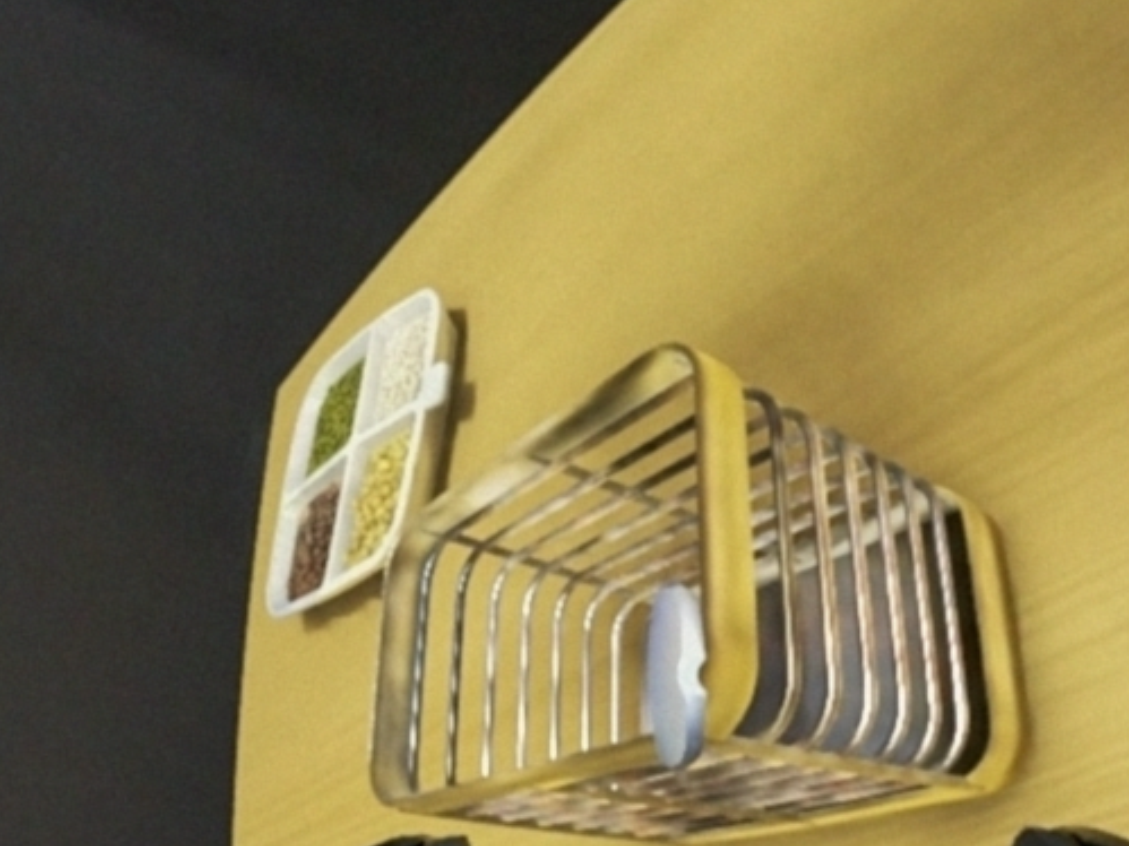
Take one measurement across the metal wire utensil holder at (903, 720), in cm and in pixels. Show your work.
True size ≈ 15.3 cm
Edge pixels: (386, 567), (1017, 624)
Apparent size = √((1017 - 386)² + (624 - 567)²) = 634 px
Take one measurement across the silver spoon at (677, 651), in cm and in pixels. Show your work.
True size ≈ 1.8 cm
Edge pixels: (677, 583), (677, 771)
Apparent size = 771 - 583 = 188 px
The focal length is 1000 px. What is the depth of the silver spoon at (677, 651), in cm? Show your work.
Depth = focal length · true size / apparent size = 1000 · 1.8 / 188 = 9.6 cm
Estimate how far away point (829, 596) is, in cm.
17.1
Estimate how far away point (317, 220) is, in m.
0.976
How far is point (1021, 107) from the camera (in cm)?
26.0
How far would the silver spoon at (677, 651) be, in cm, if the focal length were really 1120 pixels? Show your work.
Depth = focal length · true size / apparent size = 1120 · 1.8 / 188 = 10.7 cm
